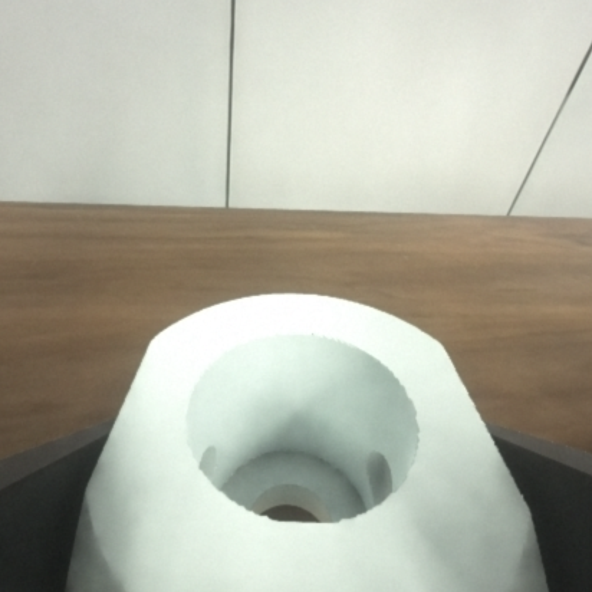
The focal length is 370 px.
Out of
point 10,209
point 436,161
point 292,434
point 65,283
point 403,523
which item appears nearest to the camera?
point 403,523

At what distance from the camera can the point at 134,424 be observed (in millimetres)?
68

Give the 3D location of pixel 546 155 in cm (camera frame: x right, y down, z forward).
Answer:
(32.6, -18.3, 51.4)

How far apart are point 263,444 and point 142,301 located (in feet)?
0.555

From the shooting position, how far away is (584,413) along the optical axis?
0.729 feet

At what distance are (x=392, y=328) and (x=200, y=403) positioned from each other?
0.168 ft

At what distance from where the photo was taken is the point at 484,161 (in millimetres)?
501

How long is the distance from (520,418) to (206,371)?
19.9 cm

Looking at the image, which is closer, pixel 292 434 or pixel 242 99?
pixel 292 434

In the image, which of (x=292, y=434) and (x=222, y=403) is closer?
(x=222, y=403)

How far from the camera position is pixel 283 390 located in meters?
0.105

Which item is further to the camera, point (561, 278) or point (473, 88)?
point (473, 88)

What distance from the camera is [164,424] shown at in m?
0.068

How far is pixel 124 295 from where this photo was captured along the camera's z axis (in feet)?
0.823

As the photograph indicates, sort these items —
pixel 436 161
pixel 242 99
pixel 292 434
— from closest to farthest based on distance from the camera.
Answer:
pixel 292 434
pixel 242 99
pixel 436 161

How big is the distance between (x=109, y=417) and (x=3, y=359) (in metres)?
0.076

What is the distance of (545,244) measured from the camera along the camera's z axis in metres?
0.432

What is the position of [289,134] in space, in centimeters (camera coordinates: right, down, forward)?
(-0.9, -18.9, 43.5)

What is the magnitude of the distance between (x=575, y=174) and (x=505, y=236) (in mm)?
205

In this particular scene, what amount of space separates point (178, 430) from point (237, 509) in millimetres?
19

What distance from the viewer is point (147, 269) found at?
11.10 inches

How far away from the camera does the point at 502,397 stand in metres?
0.223

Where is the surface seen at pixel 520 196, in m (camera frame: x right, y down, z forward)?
(0.311, -0.138, 0.542)
